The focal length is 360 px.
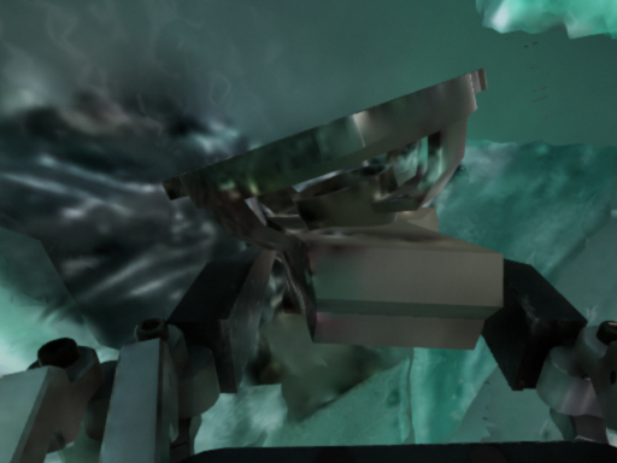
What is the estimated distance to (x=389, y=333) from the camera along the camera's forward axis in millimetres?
98

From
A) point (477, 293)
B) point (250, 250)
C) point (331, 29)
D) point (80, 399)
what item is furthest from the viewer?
point (331, 29)

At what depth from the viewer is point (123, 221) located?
5.11 inches

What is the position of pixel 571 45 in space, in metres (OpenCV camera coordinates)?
(0.092, -0.065, 0.119)

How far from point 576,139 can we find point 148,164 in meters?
0.156

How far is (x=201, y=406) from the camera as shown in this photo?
0.233 ft

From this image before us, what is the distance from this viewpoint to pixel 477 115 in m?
0.142

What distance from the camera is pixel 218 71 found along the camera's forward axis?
0.141m

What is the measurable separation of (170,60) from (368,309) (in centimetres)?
10.7

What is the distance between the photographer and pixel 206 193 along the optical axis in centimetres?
8.9

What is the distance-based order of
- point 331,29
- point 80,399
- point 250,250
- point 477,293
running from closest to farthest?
point 80,399 → point 477,293 → point 250,250 → point 331,29

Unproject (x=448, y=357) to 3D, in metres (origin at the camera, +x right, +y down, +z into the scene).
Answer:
(0.060, 0.053, 0.143)

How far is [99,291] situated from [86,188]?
1.28 inches

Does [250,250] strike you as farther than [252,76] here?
No

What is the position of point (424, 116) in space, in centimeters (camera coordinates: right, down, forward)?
(2.5, -2.4, 7.5)

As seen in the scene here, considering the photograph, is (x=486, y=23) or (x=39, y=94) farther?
(x=39, y=94)

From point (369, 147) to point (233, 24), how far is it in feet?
0.305

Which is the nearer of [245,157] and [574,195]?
[245,157]

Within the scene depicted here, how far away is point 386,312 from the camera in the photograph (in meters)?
0.094

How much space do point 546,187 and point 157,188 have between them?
5.57 inches

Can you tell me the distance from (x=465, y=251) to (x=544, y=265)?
0.070 meters

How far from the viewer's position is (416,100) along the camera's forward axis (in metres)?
0.074

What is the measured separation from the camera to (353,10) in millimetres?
134
